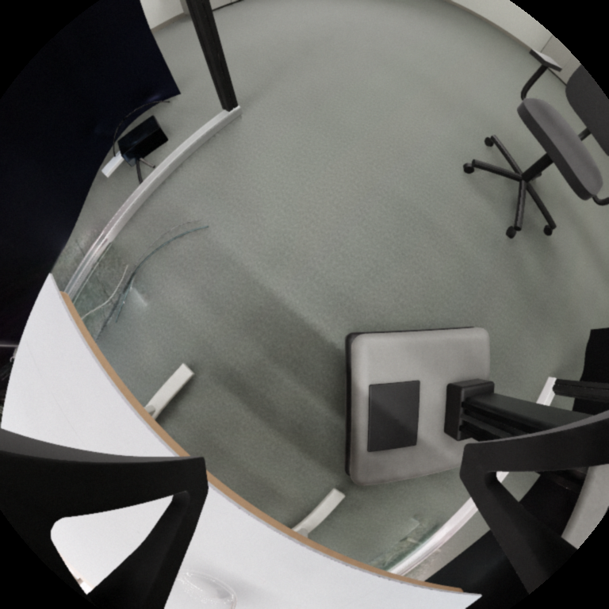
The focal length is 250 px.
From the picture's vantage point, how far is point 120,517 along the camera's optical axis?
16.1 cm

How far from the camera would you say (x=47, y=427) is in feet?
0.570

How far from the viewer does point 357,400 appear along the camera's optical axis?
0.647 m

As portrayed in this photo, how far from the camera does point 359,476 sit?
604mm

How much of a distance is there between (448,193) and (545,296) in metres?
0.727

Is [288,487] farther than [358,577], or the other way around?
[288,487]

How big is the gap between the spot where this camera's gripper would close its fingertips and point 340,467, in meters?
0.895

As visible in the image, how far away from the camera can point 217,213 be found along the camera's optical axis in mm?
909

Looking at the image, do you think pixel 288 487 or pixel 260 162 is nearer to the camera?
pixel 288 487

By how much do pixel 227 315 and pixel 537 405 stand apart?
0.939 metres

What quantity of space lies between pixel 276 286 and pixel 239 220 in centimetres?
29.9

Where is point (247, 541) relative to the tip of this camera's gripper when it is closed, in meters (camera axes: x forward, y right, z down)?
(0.095, -0.067, 0.169)

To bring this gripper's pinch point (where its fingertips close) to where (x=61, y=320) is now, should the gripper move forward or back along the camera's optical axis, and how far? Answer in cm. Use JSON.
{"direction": "forward", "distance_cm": 12.5}

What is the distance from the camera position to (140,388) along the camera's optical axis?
819 millimetres

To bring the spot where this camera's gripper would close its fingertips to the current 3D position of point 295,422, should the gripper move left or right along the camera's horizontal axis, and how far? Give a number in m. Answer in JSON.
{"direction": "left", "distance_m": 0.043}

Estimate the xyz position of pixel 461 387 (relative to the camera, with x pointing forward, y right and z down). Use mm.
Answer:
(558, 419, 220)

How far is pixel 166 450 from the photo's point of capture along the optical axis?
0.576 ft

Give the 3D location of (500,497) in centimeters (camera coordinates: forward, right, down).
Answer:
(4.4, 5.9, 5.8)

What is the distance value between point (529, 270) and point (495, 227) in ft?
0.910

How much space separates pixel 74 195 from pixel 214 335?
1129mm

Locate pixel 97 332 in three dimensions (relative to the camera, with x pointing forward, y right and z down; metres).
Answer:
(0.849, -0.915, 0.124)

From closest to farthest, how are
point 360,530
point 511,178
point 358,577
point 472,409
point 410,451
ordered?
point 358,577
point 472,409
point 410,451
point 360,530
point 511,178

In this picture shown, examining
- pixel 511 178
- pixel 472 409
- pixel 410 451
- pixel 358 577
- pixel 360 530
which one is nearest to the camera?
pixel 358 577

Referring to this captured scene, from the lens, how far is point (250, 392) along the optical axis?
2.687 feet

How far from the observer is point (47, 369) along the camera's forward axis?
18.4 cm

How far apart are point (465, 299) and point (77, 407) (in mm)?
1115

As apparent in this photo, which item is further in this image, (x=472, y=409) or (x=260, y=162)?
(x=260, y=162)
